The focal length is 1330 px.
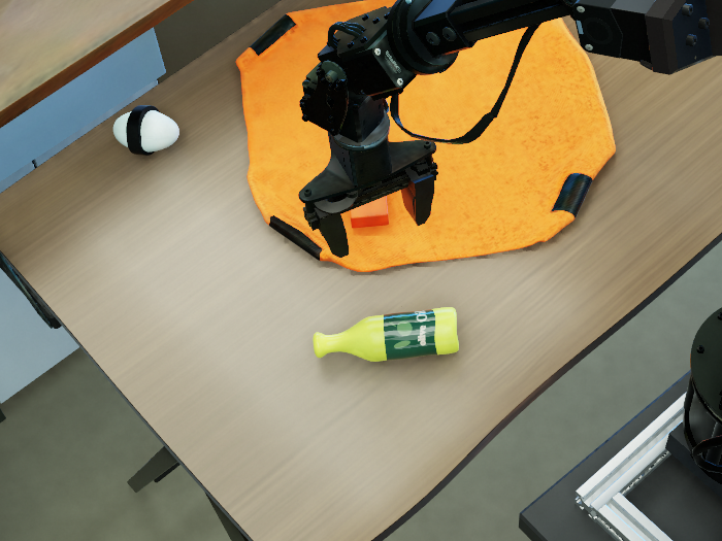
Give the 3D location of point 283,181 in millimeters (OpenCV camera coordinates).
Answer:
(-62, -71, 1067)

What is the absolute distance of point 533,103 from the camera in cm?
109.2

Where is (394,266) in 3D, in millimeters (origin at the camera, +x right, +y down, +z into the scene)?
(26, -3, 1018)

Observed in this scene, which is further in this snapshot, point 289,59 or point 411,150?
point 289,59

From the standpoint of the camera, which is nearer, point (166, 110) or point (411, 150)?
point (411, 150)

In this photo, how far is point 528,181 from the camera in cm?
104.9

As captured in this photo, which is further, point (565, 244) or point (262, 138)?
point (262, 138)

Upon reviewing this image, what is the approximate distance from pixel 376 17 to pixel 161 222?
337 millimetres

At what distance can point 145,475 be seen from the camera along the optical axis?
1.481 m

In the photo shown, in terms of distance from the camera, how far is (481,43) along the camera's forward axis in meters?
1.132

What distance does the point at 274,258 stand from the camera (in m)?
1.030

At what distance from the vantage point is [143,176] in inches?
42.66

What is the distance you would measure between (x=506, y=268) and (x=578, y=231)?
65 mm

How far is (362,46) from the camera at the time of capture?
752 mm

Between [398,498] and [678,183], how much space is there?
340 mm

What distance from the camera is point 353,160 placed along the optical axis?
882 mm

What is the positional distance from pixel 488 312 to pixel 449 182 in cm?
12.3

